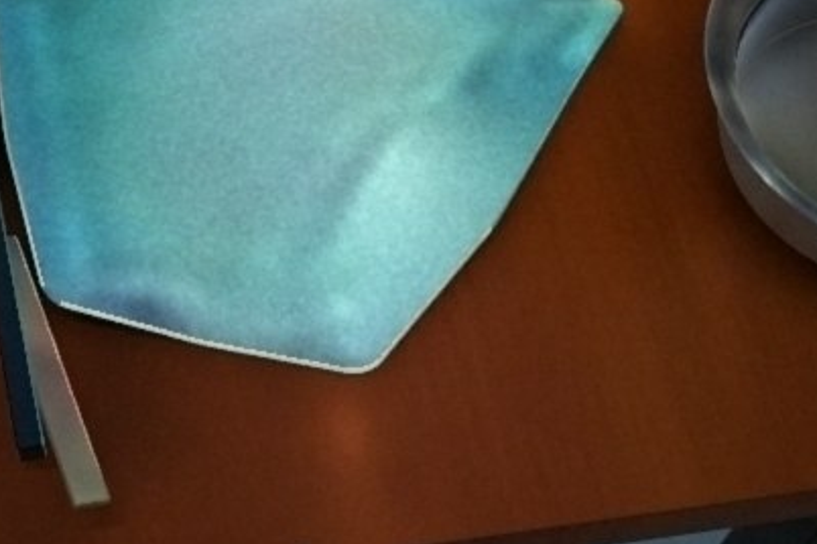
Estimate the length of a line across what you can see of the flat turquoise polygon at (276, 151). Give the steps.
Actual span ≈ 12.3 cm
Endpoints: (2, 120), (522, 180)
Apparent span = √((522 - 2)² + (180 - 120)²) = 523 px
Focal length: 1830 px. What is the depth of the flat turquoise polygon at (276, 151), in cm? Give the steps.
Distance from the camera = focal length × actual span / apparent span = 1830 × 12.3 / 523 = 43.0 cm
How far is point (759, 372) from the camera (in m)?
0.41
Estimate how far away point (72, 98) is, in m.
0.44
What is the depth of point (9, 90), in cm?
43.6
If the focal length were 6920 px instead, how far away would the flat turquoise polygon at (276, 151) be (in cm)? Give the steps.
Distance from the camera = focal length × actual span / apparent span = 6920 × 12.3 / 523 = 162.7 cm
